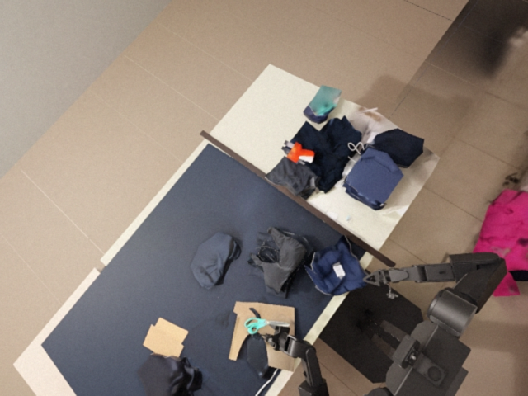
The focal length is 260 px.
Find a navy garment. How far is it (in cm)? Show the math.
Position in the image: (336, 279)
Edges: (315, 284), (358, 258)
Size in pixels = √((358 − 315)² + (284 − 258)²) = 50 px
Actual size ≈ 25.6 cm
Distance from the camera = focal length × actual size / size in pixels = 260 × 25.6 / 50 = 133.1 cm
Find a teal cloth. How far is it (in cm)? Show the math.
Position in the image: (322, 104)
Edges: (315, 94), (335, 107)
Size in pixels = √((335 − 315)² + (107 − 94)²) = 24 px
Actual size ≈ 14.8 cm
Distance from the camera = focal length × actual size / size in pixels = 260 × 14.8 / 24 = 160.3 cm
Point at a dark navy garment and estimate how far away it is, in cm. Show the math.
Position in the image: (329, 139)
Edges: (307, 166), (351, 123)
Size in pixels = √((351 − 307)² + (166 − 123)²) = 62 px
Actual size ≈ 36.4 cm
Distance from the camera = focal length × actual size / size in pixels = 260 × 36.4 / 62 = 152.6 cm
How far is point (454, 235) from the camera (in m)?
2.149
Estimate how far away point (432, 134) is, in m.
2.388
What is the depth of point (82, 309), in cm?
150.6
